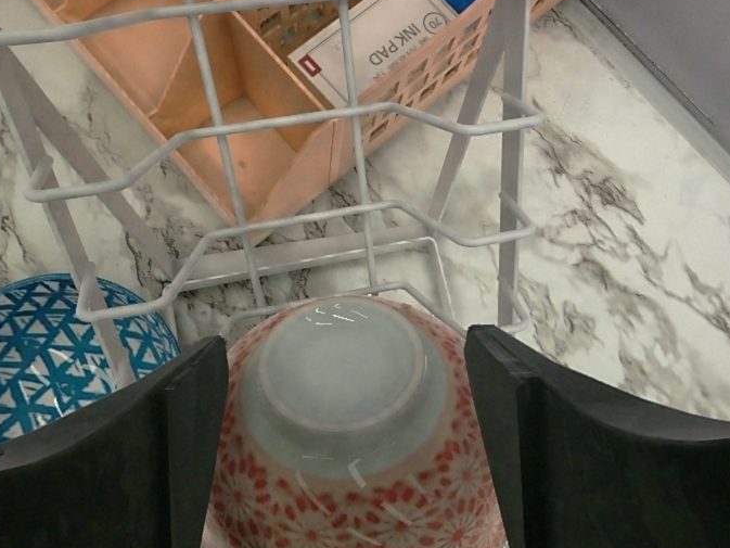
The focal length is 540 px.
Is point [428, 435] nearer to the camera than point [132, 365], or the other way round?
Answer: point [428, 435]
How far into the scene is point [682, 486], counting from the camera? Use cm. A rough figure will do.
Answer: 5 centimetres
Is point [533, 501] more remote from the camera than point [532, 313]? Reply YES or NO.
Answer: NO
